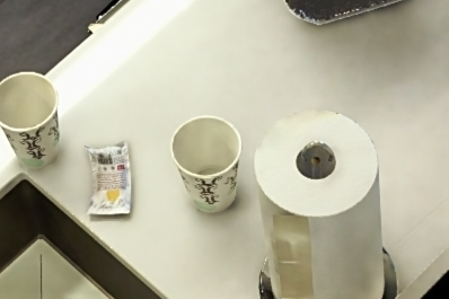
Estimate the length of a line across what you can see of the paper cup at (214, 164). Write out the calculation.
True span ≈ 7.8 cm
Opposite edges: (175, 164), (238, 164)
Span in the image = 238 - 175 = 63 px
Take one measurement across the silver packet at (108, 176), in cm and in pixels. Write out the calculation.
True span ≈ 5.0 cm
Opposite edges: (92, 177), (130, 176)
Span in the image = sqrt((130 - 92)^2 + (177 - 176)^2) = 38 px
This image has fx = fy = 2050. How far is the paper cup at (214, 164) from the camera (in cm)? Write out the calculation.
Distance = focal length * true span / span in the image = 2050 * 7.8 / 63 = 253.8 cm
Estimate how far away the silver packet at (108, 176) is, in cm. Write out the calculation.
Distance = focal length * true span / span in the image = 2050 * 5.0 / 38 = 269.7 cm
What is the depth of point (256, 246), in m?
2.585
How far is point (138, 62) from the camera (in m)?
2.783
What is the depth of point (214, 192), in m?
2.571
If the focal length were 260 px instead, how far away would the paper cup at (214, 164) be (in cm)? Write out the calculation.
Distance = focal length * true span / span in the image = 260 * 7.8 / 63 = 32.2 cm
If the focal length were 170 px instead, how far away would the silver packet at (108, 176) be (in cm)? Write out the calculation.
Distance = focal length * true span / span in the image = 170 * 5.0 / 38 = 22.4 cm
